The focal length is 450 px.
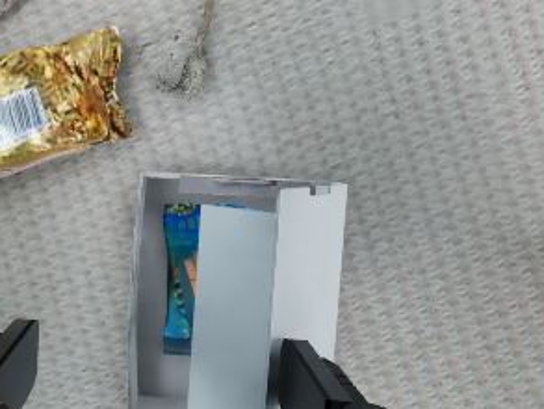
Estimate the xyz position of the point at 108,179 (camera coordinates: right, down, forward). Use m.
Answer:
(-0.092, -0.014, 0.236)

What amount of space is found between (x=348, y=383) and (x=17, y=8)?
0.24 metres

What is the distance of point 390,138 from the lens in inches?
10.61

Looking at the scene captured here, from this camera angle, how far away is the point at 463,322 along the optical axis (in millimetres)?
287

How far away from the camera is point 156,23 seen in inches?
9.24

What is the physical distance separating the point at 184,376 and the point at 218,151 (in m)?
0.13

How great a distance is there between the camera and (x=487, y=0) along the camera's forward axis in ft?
0.90

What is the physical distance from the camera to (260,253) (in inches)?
5.53

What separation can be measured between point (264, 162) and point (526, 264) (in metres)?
0.15

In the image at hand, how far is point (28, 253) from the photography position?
230 millimetres

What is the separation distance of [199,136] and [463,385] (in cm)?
19.7

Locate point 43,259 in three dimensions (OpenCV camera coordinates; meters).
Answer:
(-0.130, 0.032, 0.233)

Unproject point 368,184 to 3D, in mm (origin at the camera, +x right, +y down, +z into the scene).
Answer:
(46, -12, 269)

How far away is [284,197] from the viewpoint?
141mm

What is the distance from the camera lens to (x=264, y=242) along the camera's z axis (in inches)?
5.51

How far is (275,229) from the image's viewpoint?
0.14 meters
